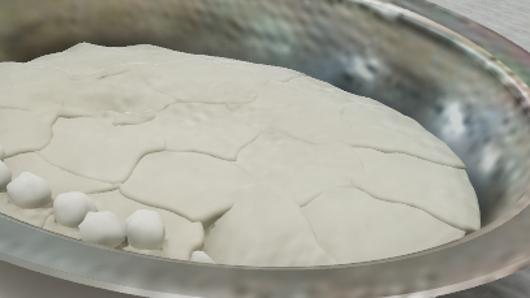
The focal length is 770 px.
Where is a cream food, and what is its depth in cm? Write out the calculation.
Location: (227, 138)
Edges: (151, 120), (257, 137)
Size in pixels = sqrt((257 - 151)^2 + (137 - 120)^2) = 107 px
True size ≈ 2.1 cm
Depth = focal length * true size / size in pixels = 770 * 2.1 / 107 = 15.1 cm
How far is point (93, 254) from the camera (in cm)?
9.4
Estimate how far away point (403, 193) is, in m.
0.14
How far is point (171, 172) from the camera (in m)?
0.13
